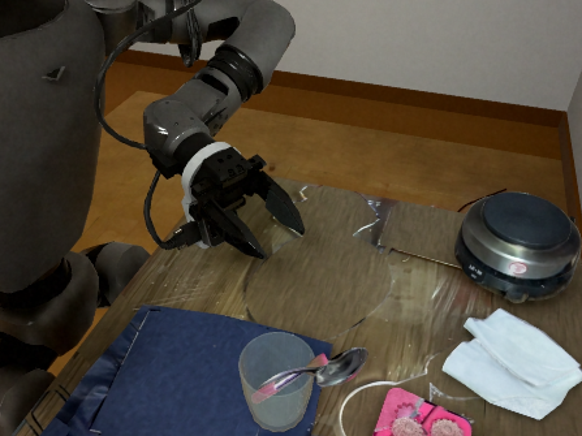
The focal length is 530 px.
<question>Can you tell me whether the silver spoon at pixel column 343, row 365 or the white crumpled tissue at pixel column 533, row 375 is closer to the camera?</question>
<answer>The silver spoon.</answer>
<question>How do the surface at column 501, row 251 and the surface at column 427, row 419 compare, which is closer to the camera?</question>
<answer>The surface at column 427, row 419.</answer>
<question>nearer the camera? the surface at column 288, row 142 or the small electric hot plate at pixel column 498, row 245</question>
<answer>The small electric hot plate at pixel column 498, row 245.</answer>
